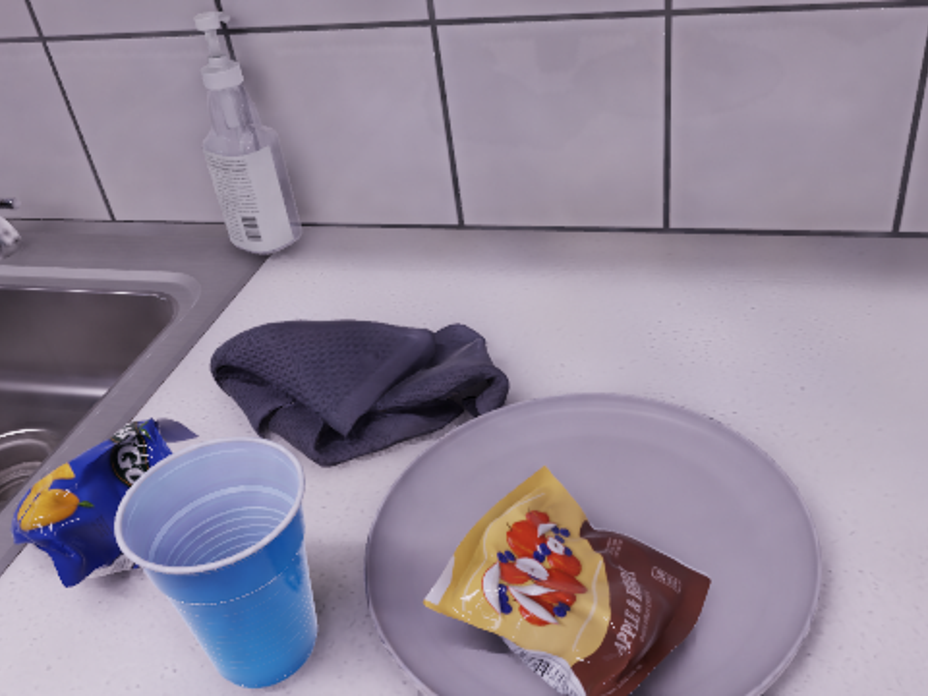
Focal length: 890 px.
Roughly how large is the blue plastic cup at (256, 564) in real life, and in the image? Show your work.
Real size ≈ 12.7 cm
Endpoints: (170, 455), (314, 637)
Apparent size = √((314 - 170)² + (637 - 455)²) = 232 px
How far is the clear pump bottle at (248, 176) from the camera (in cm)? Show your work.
Real size ≈ 15.9 cm
Endpoints: (227, 88), (268, 253)
Apparent size = √((268 - 227)² + (253 - 88)²) = 170 px
Distance from the camera = focal length × real size / apparent size = 890 × 15.9 / 170 = 83.2 cm
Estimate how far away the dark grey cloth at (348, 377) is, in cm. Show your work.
Real size ≈ 19.3 cm
Endpoints: (243, 413), (480, 334)
Apparent size = √((480 - 243)² + (413 - 334)²) = 250 px
Distance from the camera = focal length × real size / apparent size = 890 × 19.3 / 250 = 68.7 cm
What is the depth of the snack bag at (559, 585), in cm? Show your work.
Real size ≈ 12.2 cm
Endpoints: (473, 528), (666, 657)
Apparent size = √((666 - 473)² + (657 - 528)²) = 232 px
Distance from the camera = focal length × real size / apparent size = 890 × 12.2 / 232 = 46.8 cm
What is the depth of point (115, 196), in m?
0.97
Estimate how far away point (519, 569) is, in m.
0.47
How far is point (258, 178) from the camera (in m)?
0.83
